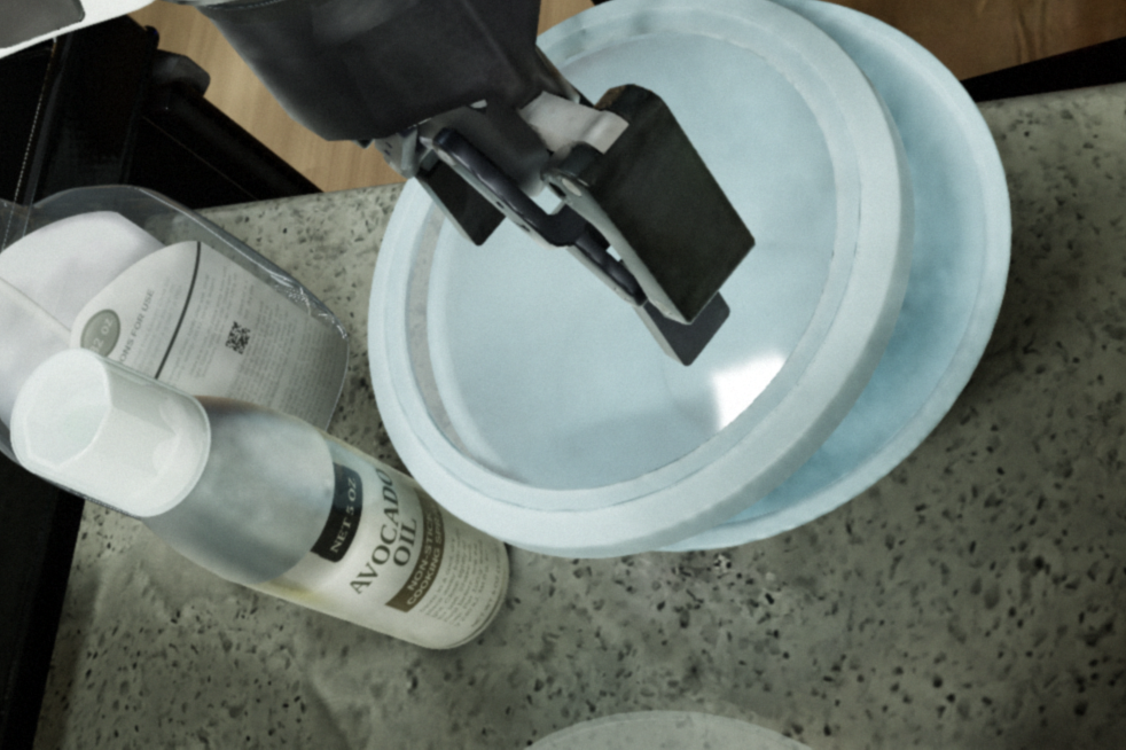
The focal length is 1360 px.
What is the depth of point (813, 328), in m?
0.366
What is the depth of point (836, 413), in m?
0.361
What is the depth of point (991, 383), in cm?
43.7
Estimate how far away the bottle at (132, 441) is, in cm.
34.9
